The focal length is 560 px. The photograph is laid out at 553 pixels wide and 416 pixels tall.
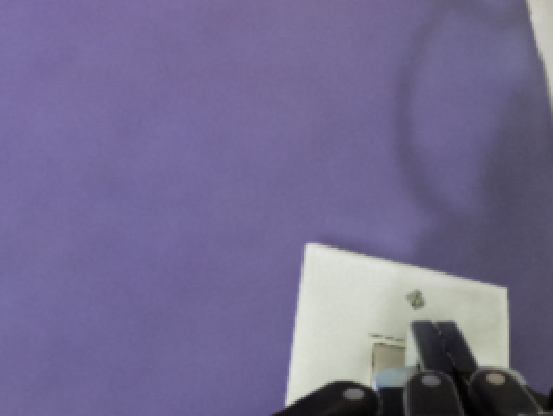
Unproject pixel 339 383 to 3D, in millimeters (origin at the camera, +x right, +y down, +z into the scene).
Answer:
(14, 39, 119)

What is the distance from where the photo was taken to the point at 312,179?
0.691 ft

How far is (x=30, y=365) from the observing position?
0.516ft

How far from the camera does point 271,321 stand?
180 millimetres

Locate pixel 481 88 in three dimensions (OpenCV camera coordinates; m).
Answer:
(0.099, -0.060, 0.258)

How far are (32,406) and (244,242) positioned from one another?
88mm

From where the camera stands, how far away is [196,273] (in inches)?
7.22

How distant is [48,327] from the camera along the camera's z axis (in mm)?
164

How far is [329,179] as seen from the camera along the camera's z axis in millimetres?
212

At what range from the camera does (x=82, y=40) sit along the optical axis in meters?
0.224

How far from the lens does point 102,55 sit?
222 mm

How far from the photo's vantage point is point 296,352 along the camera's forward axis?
0.171m

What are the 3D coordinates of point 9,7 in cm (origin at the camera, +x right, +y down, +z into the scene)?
(-12.2, -9.2, 22.8)
